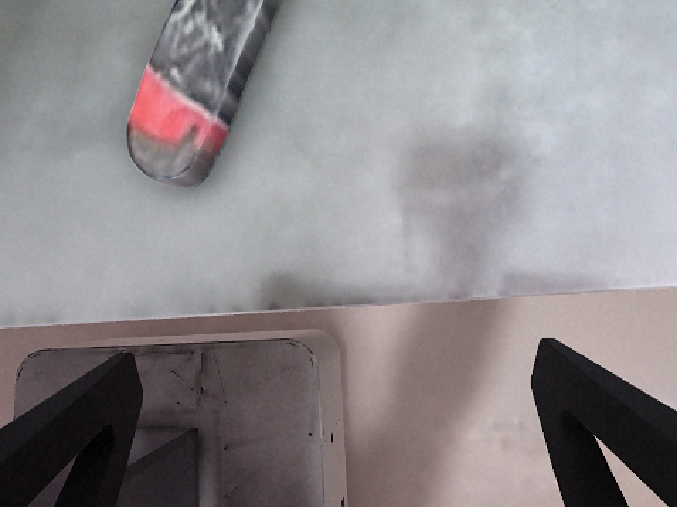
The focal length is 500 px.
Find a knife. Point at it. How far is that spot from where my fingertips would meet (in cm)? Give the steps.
Where the fingertips would meet: pixel (336, 367), depth ≈ 11.3 cm
Knife: pixel (190, 118), depth ≈ 20.8 cm
Forward = object depth - fingertip depth = 20.8 - 11.3 = 9.5 cm
Right of the fingertips ≈ -6.3 cm
Down from the fingertips ≈ -7.4 cm
Straight-line distance = √(forward² + right² + down²) = √(9.5² + (-6.3)² + (-7.4)²) = 13.6 cm
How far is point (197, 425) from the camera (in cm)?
75.5
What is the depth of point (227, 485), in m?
0.732
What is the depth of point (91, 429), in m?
0.091
